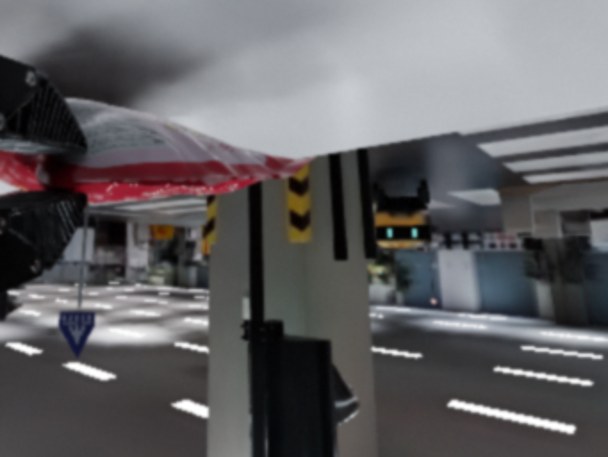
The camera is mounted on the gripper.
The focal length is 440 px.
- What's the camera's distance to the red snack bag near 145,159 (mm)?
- 189 mm.
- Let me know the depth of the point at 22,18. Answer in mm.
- 197 mm.
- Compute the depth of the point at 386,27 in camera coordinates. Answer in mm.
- 249 mm.
